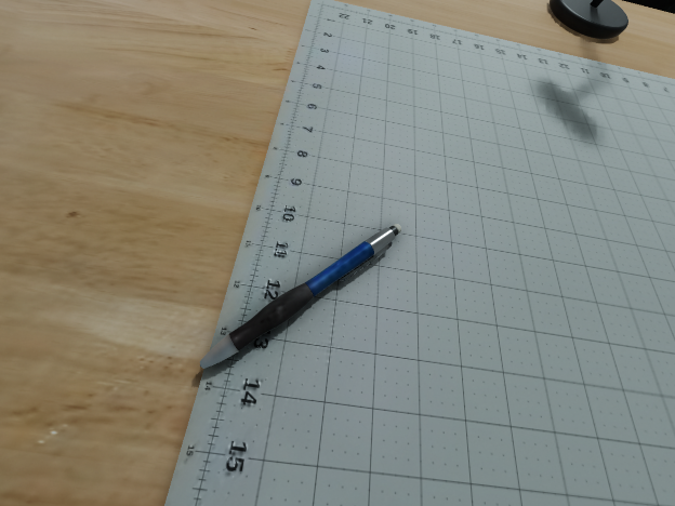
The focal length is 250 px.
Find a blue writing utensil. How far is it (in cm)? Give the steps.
Pixel: (343, 266)
Opposite edges: (200, 363), (401, 229)
Size in pixels = √((401 - 200)² + (363 - 229)²) = 242 px
Actual size ≈ 13.4 cm
Distance from the camera = focal length × actual size / size in pixels = 250 × 13.4 / 242 = 13.8 cm
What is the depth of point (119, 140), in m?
0.17
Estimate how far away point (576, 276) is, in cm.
17.4
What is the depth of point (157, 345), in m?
0.13
